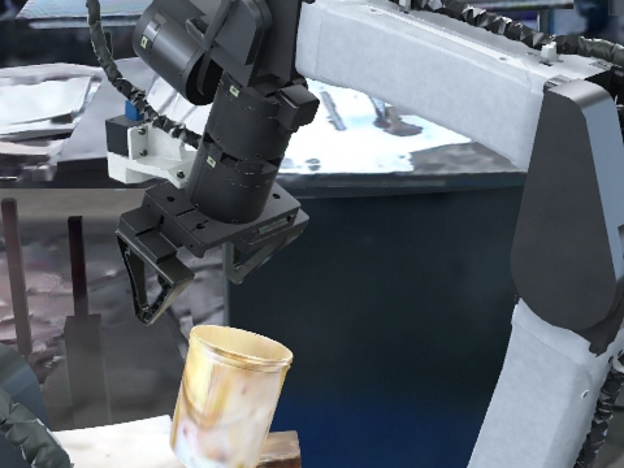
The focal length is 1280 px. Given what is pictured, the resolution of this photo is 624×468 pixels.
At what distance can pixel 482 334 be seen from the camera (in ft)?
8.502

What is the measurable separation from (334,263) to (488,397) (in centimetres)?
46.6

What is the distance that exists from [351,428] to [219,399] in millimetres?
1487

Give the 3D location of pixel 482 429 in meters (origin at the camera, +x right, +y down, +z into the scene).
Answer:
(0.101, 0.116, 0.761)

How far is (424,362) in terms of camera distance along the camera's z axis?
2574 mm

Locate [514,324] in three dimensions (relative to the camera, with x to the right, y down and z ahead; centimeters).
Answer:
(11.2, 5.0, 71.3)

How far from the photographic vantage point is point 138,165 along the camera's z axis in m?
0.916

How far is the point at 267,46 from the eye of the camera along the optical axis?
0.779 metres

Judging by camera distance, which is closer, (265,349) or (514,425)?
(514,425)

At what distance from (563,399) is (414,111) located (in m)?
0.182

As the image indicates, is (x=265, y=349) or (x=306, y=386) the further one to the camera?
(x=306, y=386)

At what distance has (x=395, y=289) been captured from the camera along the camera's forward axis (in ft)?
8.211

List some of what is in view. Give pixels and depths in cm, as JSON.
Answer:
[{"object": "yellow cylindrical container", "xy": [243, 391], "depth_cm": 112.7}]

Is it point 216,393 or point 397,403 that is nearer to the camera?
point 216,393

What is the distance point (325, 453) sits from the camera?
8.505ft

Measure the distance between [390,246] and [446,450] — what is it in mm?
485

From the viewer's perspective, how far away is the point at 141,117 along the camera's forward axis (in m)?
0.930

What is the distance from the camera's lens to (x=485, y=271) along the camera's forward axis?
2541 mm
